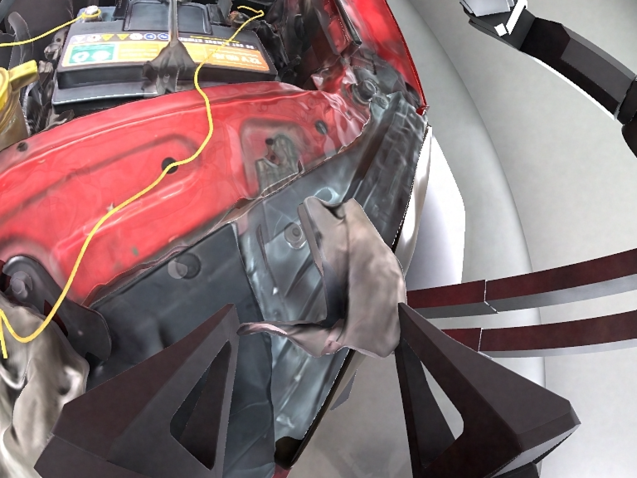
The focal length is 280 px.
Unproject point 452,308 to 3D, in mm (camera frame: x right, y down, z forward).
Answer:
(272, 141, 522)

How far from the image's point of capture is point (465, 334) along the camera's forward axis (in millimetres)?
450

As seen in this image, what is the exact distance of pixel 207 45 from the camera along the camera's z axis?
0.763 ft

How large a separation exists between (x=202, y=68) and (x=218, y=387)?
0.879 feet

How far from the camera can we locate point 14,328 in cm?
7.8

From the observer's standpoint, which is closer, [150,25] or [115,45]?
[115,45]

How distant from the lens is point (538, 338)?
329mm

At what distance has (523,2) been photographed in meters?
0.267

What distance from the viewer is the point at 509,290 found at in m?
0.416

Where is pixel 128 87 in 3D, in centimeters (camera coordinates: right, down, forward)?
(-17.4, -13.8, 19.3)

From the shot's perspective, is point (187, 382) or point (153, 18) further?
point (153, 18)

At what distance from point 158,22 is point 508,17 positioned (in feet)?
1.576

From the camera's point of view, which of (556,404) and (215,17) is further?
(215,17)

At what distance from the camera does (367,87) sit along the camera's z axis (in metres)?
0.273

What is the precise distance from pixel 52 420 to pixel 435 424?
6.68 inches

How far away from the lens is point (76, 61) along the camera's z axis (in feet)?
0.484

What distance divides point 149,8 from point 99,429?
371mm
